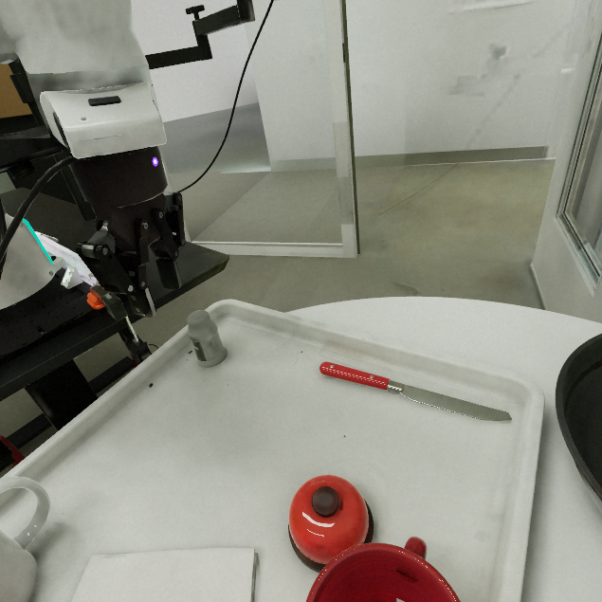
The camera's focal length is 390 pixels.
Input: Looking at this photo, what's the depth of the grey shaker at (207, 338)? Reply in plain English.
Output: I'd say 19.4 inches.
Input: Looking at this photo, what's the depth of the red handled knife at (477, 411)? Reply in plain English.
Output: I'd say 15.7 inches.
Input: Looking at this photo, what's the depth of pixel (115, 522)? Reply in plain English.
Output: I'd say 14.0 inches.
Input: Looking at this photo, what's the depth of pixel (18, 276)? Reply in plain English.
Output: I'd say 21.3 inches.
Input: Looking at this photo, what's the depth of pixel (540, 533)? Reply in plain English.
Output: I'd say 12.1 inches.
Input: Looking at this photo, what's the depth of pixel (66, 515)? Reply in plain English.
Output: I'd say 14.5 inches.
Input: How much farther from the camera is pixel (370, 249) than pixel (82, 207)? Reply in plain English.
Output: Pixel (370, 249) is 53.8 inches farther back.
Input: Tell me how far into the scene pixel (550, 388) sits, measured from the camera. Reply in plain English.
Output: It's about 16.6 inches away.
